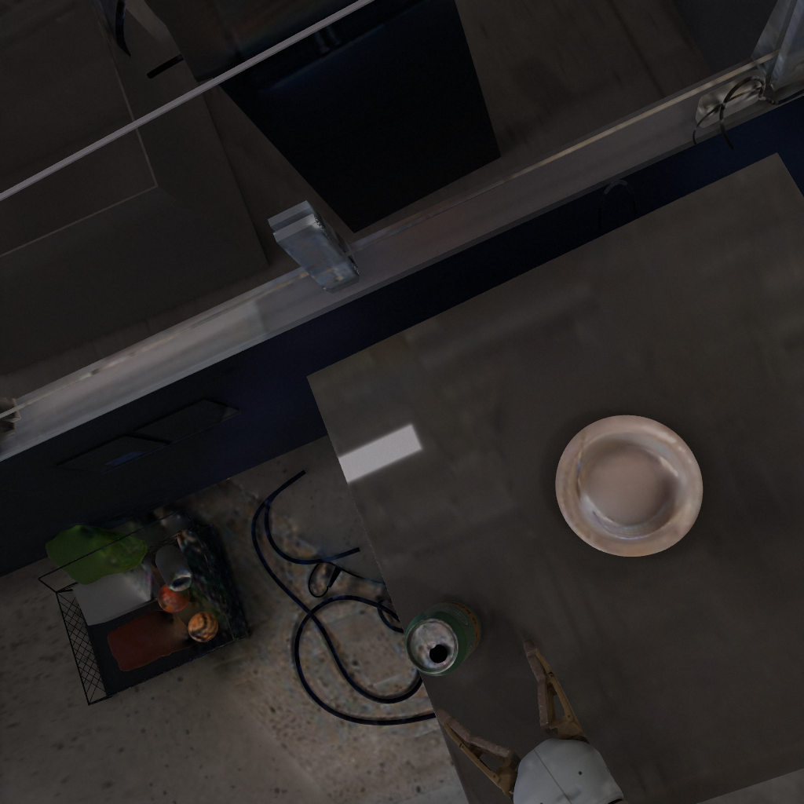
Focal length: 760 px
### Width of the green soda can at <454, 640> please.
0.06 m

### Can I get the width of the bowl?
0.15 m

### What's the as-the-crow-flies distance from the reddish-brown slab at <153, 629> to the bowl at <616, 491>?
1.41 m

